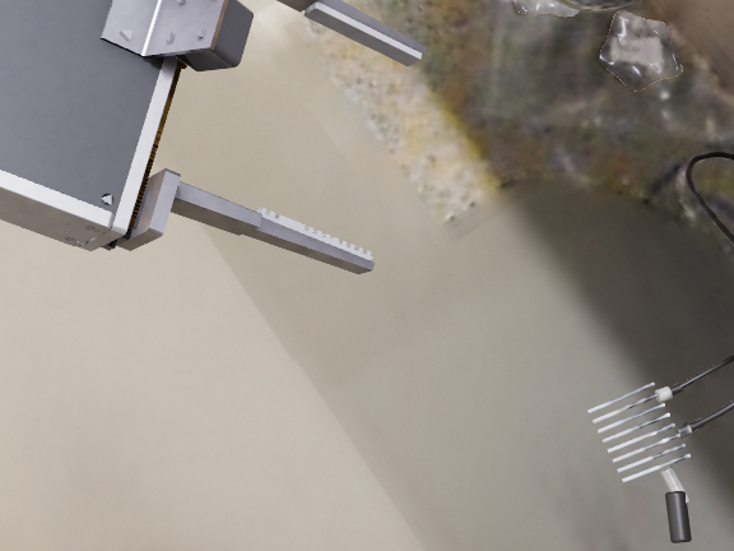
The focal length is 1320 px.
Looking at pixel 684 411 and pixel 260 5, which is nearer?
pixel 684 411

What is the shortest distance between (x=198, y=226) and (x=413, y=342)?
0.297 metres

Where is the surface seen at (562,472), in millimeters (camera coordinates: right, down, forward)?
(230, 232, 1550)

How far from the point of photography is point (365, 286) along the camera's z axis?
1.596 metres

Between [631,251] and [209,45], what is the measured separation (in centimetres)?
120.0

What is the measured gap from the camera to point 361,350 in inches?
62.13

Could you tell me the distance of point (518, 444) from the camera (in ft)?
5.105

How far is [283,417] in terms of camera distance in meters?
1.558

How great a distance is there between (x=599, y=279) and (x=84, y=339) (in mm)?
622

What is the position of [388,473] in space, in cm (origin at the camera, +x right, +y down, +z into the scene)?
(2.5, 23.2, 154.6)

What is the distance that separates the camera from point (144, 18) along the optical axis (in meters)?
0.498

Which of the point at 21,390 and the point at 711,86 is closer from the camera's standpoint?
the point at 21,390

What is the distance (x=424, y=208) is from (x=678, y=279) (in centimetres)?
32.1

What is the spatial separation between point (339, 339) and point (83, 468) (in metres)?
0.333

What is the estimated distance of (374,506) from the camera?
153.7cm

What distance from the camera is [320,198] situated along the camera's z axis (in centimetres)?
162.0

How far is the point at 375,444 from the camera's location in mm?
1553

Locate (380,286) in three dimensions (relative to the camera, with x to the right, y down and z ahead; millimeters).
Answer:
(16, 13, 1596)

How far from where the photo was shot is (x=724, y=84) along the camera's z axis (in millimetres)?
1663

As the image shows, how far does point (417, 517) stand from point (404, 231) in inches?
13.52

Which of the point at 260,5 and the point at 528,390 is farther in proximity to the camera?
the point at 260,5
